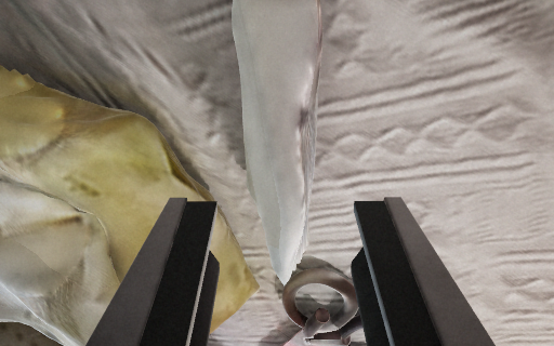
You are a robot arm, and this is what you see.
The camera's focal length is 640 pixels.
<question>is the camera less than 100 millimetres away from the white pointed sheet located at (279, 161)
(Y/N)</question>
<answer>N</answer>
<question>Compute the depth of the point at (71, 293) in camera coordinates.</question>
<answer>It's roughly 268 millimetres from the lens.</answer>
<question>camera to the point at (317, 18) distance pls</question>
<answer>The point at (317, 18) sits about 178 millimetres away.</answer>
<question>whether the point at (314, 271) is farther from the viewer than the point at (265, 54)
(Y/N)</question>
<answer>Y</answer>
<question>between the point at (38, 273) and the point at (369, 277) which is further from camera</question>
<answer>Looks like the point at (38, 273).</answer>
<question>What is the distance between the camera and the point at (249, 188)?</question>
<answer>246 millimetres.</answer>
